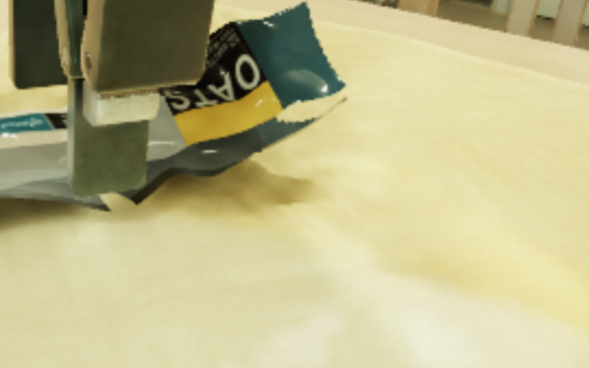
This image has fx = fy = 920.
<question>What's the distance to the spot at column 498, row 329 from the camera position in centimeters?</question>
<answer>Somewhere near 25.0 centimeters.</answer>
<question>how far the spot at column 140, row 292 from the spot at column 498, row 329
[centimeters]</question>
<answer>9.7 centimeters</answer>
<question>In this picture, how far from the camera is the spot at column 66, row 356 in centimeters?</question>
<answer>Approximately 23.0 centimeters.</answer>
